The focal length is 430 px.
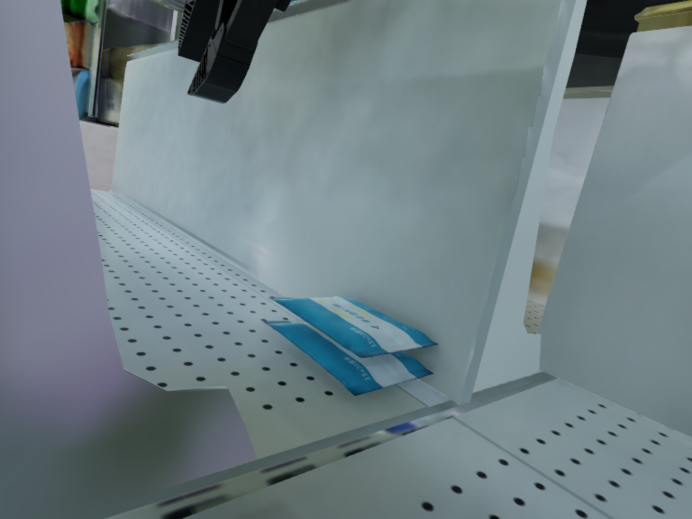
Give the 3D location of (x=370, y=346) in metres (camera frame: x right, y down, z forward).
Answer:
(0.018, 0.063, 0.306)

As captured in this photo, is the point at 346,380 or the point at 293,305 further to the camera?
the point at 293,305

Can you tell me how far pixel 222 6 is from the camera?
1.088 feet

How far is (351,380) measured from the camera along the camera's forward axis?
0.30 m

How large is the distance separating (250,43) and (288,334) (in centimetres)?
23.2

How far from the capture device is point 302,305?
36.1 centimetres

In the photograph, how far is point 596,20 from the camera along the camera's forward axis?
2.319 ft

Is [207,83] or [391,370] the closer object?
[391,370]

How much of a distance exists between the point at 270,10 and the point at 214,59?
0.06 m

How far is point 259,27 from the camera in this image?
33.1cm

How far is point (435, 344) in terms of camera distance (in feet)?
1.10

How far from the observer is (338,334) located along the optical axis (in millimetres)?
313

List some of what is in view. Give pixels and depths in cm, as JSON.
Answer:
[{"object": "wipe packet", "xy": [356, 324], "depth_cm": 33.6}]

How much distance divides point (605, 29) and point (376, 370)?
2.471 feet

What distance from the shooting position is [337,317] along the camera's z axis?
1.130 feet

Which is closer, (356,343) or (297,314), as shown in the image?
(356,343)

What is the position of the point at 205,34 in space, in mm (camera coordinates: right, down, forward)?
(-127, -204, 406)

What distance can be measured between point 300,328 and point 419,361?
0.10 m
